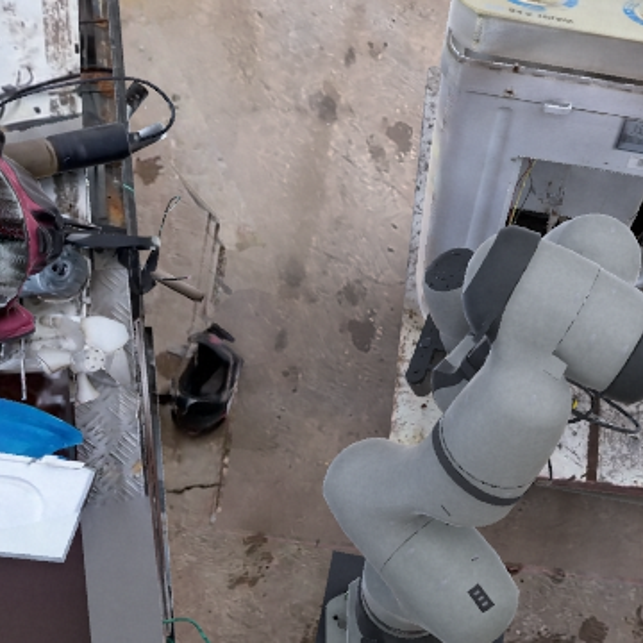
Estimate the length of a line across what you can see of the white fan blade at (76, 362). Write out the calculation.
True span ≈ 11.2 cm
Edges: (46, 375), (124, 343)
Apparent span = √((124 - 46)² + (375 - 343)²) = 84 px
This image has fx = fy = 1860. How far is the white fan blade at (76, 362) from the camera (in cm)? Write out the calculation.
Depth = focal length · true span / apparent span = 1860 · 11.2 / 84 = 248.0 cm
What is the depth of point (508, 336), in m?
1.772
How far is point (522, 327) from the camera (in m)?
1.764
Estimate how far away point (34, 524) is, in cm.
238.0
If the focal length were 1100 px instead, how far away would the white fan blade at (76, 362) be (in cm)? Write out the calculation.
Depth = focal length · true span / apparent span = 1100 · 11.2 / 84 = 146.7 cm
